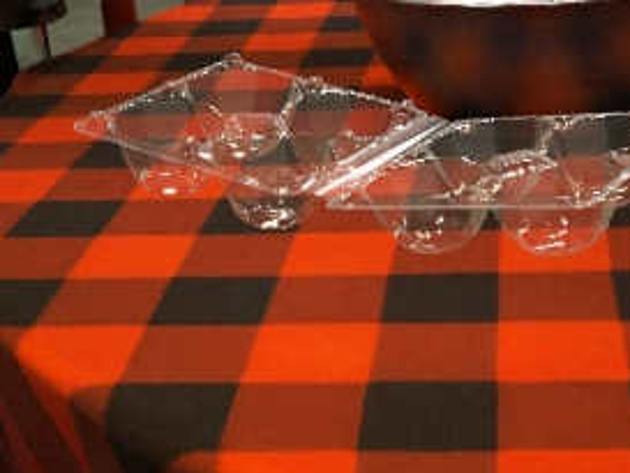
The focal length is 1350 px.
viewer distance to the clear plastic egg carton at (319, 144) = 54.6 cm
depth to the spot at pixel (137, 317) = 47.2 cm
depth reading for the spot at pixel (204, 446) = 38.6 cm
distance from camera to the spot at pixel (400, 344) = 43.4 cm
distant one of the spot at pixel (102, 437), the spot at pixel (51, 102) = The spot at pixel (51, 102)
